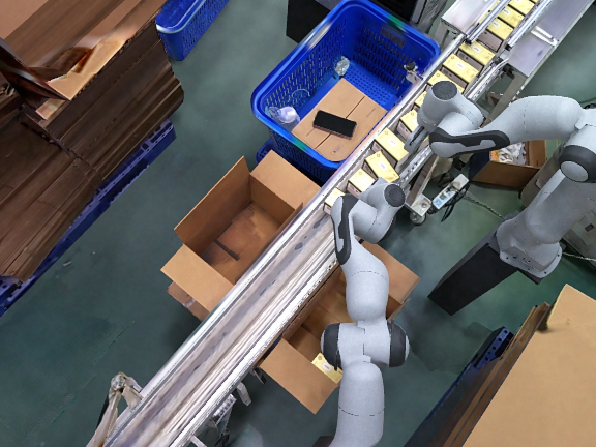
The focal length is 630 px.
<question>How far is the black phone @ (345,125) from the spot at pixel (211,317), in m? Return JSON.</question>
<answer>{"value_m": 0.96}</answer>
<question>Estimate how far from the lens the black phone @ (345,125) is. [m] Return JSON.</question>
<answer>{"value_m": 2.51}</answer>
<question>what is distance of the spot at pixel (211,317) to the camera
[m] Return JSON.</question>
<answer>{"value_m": 2.03}</answer>
